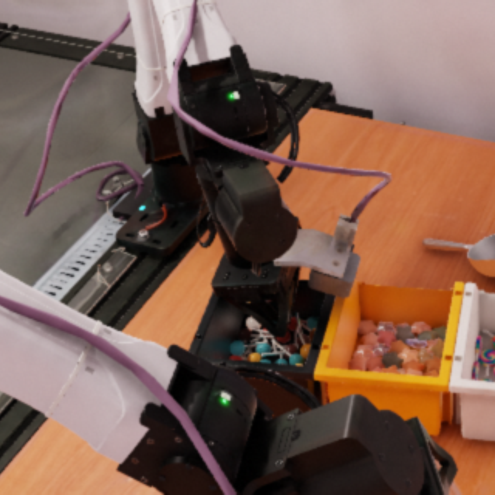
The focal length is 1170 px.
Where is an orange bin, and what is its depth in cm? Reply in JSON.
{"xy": [430, 409], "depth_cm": 105.9}
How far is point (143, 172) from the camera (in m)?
1.455
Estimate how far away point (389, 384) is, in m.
1.036
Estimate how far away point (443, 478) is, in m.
0.860
